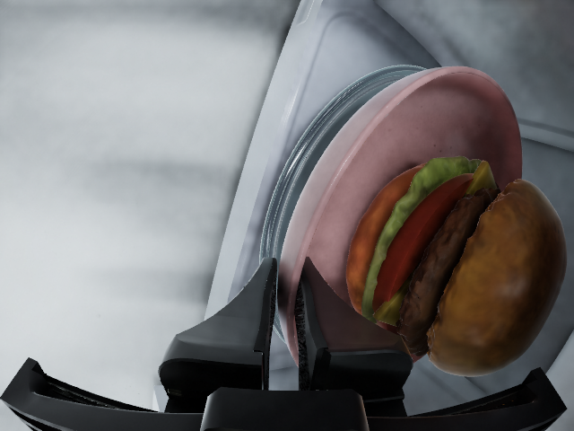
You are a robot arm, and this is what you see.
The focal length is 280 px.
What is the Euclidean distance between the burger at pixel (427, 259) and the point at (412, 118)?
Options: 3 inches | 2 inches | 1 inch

3 inches

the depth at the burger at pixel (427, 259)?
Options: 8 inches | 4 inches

4 inches

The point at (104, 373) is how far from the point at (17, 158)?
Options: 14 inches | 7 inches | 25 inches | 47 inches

7 inches

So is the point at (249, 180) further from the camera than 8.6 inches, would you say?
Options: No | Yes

No

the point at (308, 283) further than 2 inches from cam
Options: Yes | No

Yes

